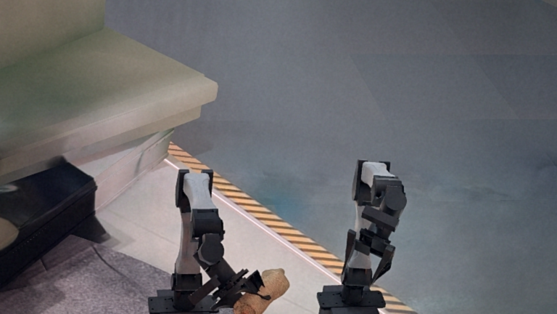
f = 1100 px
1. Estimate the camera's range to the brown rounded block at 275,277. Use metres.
2.75
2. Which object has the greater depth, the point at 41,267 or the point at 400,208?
point at 41,267
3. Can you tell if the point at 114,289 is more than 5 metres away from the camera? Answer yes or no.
No
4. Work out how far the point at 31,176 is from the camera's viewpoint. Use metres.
3.92
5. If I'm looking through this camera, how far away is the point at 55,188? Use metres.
3.87
